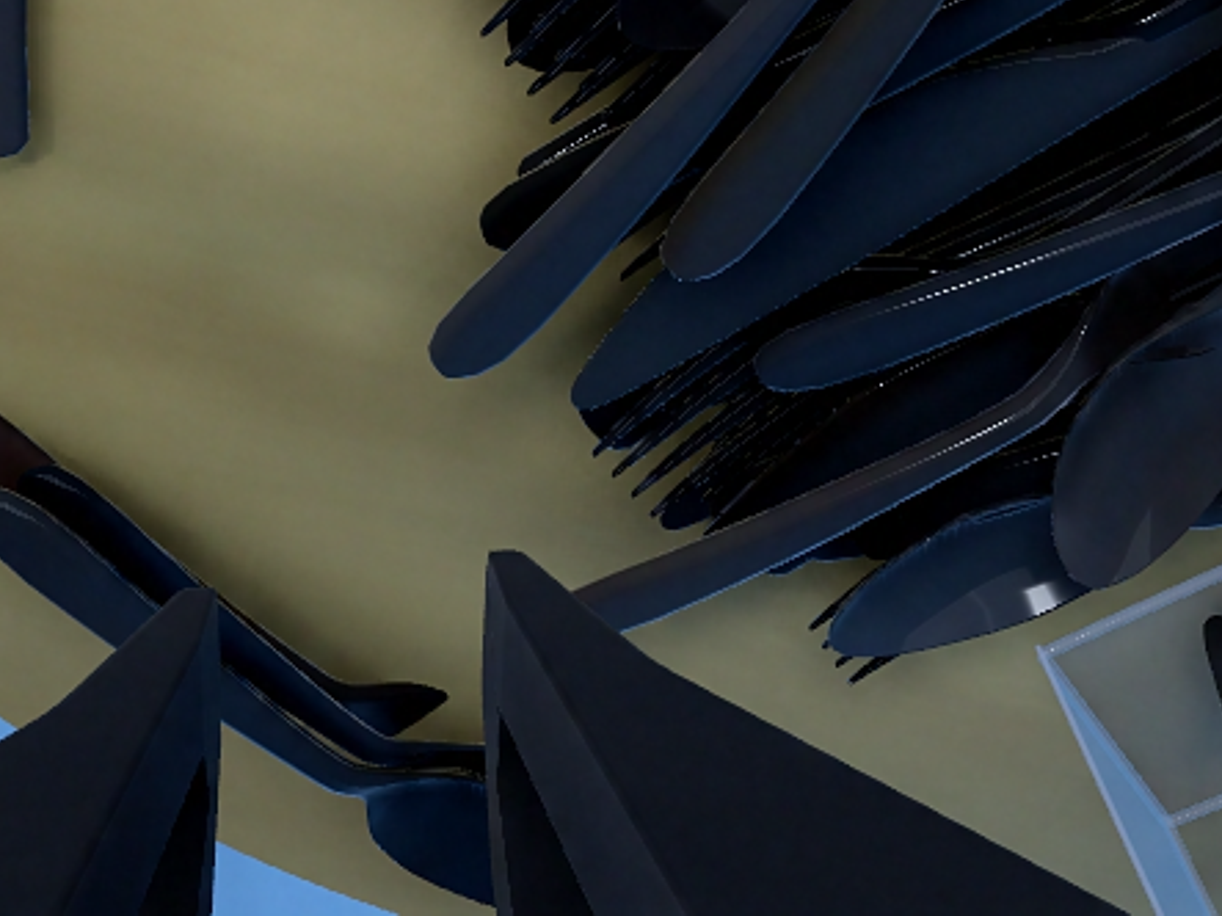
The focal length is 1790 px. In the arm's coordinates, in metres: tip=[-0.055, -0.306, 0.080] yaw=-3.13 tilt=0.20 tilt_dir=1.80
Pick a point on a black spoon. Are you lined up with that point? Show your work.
Black spoon: pixel (886, 486)
Going straight down, the gripper lands at: (315, 20)
Offset right in the image ≈ 0.078 m
Offset up in the image ≈ -0.059 m
Image right, in the arm's axes = (cos(yaw), sin(yaw)) = (cos(-3.13), sin(-3.13)) = (-1.000, -0.012)
Image up, in the arm's axes = (-sin(yaw), cos(yaw)) = (0.012, -1.000)
Move = offset right × image right + offset up × image up = 0.078 × (-1.000, -0.012) + (-0.059) × (0.012, -1.000) = (-0.079, 0.058) m
New position = tip + move = (-0.055, -0.306) + (-0.079, 0.058) = (-0.134, -0.248) m
Length of the move = √((-0.079)² + 0.058²) = 0.098 m
Lined up (within 0.02 m)? 0.098 ≥ 0.02, so no
